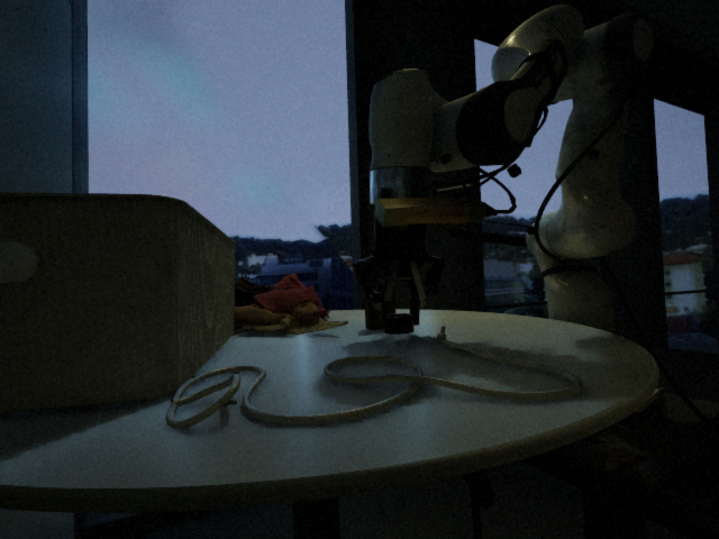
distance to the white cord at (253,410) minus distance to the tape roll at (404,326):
-28.8 centimeters
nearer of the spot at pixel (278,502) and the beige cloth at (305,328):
The spot at pixel (278,502)
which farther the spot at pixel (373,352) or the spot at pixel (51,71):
The spot at pixel (51,71)
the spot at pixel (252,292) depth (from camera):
70.1 centimeters
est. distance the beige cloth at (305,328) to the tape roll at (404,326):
21.2 centimeters
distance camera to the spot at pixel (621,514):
47.5 centimeters
